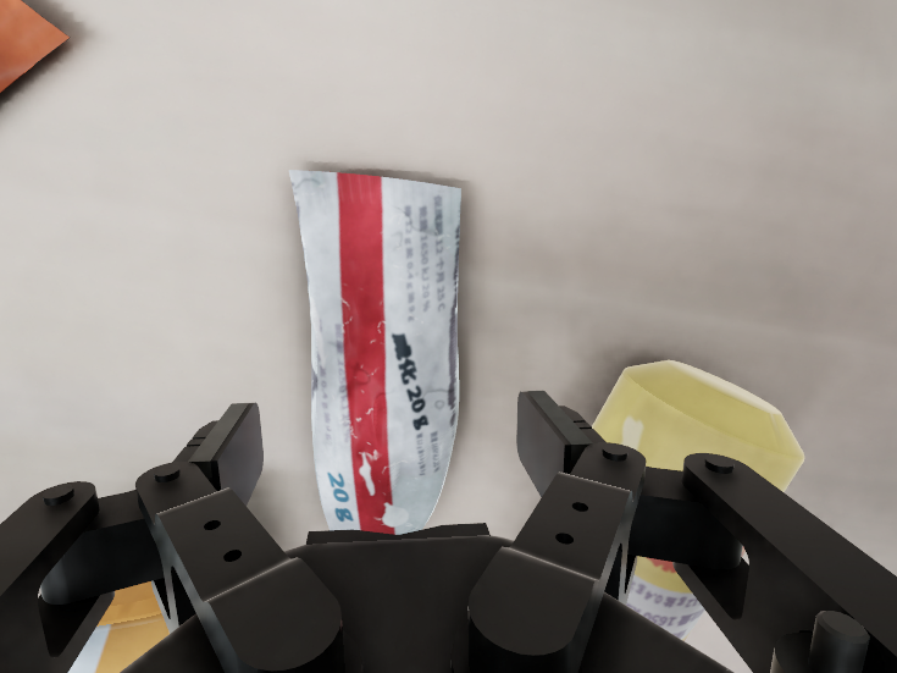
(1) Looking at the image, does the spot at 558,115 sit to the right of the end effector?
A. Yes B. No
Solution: A.
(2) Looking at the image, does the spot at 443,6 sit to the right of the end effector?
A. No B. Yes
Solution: B.
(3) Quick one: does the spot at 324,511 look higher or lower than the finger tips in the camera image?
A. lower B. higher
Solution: A.
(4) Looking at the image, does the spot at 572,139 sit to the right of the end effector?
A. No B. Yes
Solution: B.
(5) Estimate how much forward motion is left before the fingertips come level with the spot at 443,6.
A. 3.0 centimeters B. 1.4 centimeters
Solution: A.
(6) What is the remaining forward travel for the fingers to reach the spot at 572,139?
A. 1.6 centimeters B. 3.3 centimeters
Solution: B.
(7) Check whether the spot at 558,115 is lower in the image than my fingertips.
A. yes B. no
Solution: B.
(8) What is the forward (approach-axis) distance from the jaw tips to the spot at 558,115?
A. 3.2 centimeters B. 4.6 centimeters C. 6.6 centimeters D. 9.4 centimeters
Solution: A.
